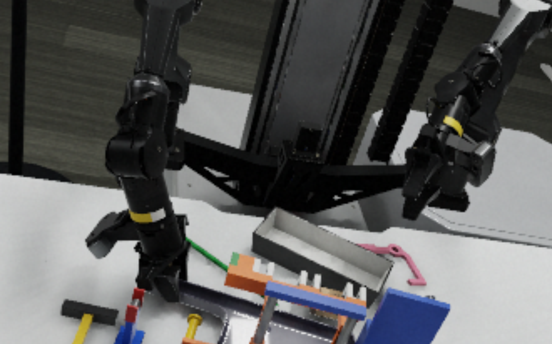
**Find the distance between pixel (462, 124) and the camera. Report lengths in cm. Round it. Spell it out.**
One hundred four centimetres.

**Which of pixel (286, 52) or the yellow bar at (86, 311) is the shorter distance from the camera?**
The yellow bar at (86, 311).

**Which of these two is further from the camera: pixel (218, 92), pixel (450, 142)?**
Pixel (218, 92).

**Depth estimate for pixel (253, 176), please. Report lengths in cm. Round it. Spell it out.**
One hundred forty-four centimetres.

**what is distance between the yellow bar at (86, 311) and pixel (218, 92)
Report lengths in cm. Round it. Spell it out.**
One hundred sixteen centimetres.

